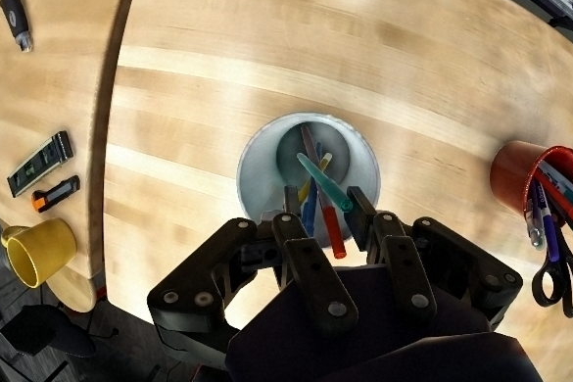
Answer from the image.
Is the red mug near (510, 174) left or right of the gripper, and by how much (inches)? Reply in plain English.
The off-center distance of the red mug near (510, 174) from the gripper centerline is 8.4 in to the right.
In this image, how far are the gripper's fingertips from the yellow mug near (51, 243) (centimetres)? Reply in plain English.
The distance separating the yellow mug near (51, 243) from the fingertips is 41.0 cm.
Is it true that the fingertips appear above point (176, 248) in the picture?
Yes.
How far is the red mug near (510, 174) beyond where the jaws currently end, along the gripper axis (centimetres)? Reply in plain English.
The red mug near (510, 174) lies ahead of the gripper tips, along the gripper axis, by 5.5 cm.
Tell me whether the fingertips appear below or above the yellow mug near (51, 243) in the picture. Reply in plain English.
In the picture, the fingertips are above the yellow mug near (51, 243).
